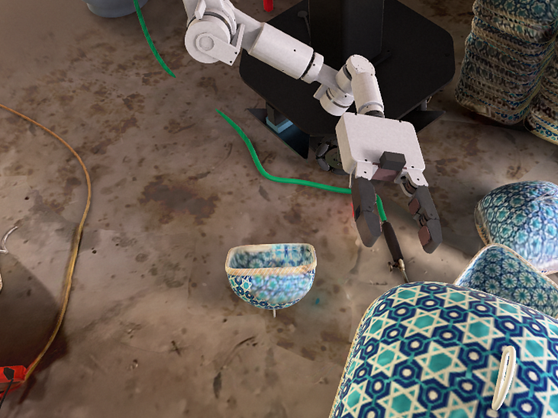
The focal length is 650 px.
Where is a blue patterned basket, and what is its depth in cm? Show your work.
Location: (293, 271)
Edge pixels: (229, 280), (313, 280)
Size in pixels = 313 - 229 = 84 px
Real size: about 19.5 cm
Distance from the camera = focal length * real size / size in pixels = 650 * 19.5 / 84 = 150.9 cm
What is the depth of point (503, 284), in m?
1.56
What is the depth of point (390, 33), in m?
1.79
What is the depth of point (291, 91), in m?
1.70
